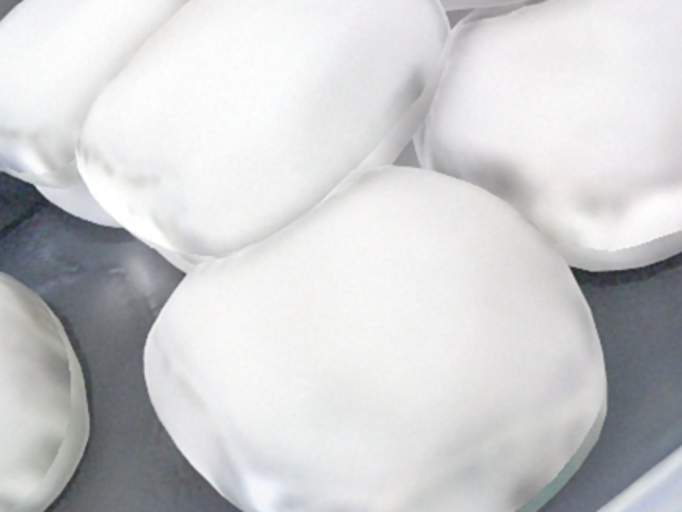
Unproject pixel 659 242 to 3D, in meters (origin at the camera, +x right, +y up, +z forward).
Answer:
(0.067, 0.003, 0.151)

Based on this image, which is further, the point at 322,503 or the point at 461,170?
the point at 461,170

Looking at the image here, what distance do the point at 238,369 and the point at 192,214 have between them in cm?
3.9

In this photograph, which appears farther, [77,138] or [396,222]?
[77,138]

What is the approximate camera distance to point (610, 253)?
0.504ft

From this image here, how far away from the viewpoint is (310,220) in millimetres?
156

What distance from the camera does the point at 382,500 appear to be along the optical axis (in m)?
0.12

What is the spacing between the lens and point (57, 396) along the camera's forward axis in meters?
0.19

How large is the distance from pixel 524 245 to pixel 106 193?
107 millimetres

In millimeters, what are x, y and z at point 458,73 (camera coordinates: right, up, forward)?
(29, 45, 170)

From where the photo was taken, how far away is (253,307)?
14.7cm

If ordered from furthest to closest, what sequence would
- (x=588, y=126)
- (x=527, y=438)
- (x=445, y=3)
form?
(x=445, y=3) → (x=588, y=126) → (x=527, y=438)

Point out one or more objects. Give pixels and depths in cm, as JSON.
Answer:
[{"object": "wrapped rice packet", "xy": [260, 57], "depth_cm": 16.2}]

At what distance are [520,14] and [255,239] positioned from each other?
87mm

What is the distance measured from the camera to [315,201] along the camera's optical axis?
158 millimetres

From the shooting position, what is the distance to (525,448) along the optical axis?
0.12 metres

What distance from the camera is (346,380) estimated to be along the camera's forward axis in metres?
0.13

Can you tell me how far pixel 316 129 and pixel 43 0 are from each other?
0.470 feet
